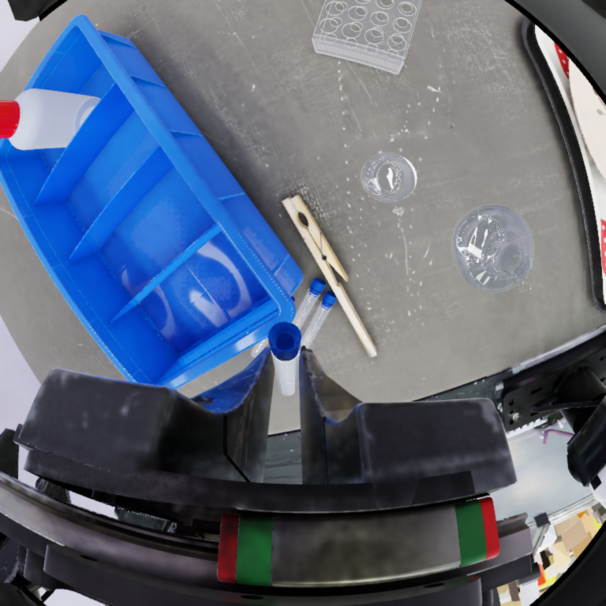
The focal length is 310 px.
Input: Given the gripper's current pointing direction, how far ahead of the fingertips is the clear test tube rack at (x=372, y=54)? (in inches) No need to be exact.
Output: 7 in
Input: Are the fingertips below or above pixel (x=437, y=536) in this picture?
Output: above
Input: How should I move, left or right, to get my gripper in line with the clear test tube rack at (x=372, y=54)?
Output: right
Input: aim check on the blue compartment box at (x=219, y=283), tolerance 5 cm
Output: no
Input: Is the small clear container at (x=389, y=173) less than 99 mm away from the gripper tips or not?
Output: no
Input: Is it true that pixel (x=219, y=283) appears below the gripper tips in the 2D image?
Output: no
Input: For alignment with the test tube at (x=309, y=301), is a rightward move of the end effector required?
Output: yes
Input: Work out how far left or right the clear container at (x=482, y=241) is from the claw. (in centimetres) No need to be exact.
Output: right 14 cm
